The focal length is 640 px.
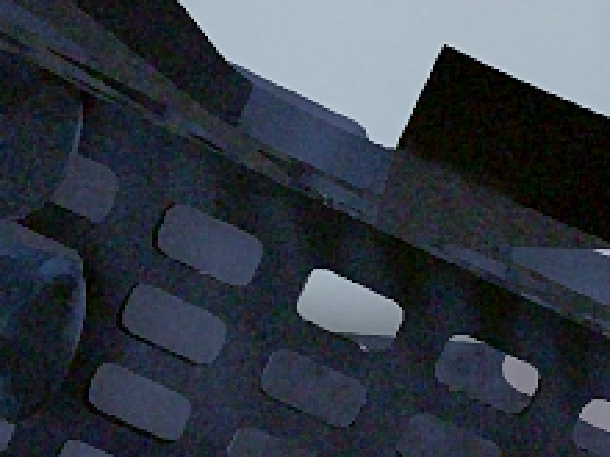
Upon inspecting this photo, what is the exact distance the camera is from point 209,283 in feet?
0.397

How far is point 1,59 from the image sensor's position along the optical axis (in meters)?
0.103

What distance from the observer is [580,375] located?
113mm

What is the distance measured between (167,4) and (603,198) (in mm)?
18

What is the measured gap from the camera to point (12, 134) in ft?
0.401

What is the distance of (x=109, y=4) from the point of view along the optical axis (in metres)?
0.023

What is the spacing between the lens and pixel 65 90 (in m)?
0.113

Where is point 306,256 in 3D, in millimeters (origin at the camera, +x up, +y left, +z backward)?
(-6, -1, -119)

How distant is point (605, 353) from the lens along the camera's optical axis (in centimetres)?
11.3

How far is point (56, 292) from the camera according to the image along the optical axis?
11.8 centimetres

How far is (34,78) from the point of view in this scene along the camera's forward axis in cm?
10.3

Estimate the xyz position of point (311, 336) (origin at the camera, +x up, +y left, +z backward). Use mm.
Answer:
(-21, -2, -119)

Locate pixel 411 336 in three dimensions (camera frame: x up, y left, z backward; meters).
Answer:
(-0.021, -0.021, -0.117)
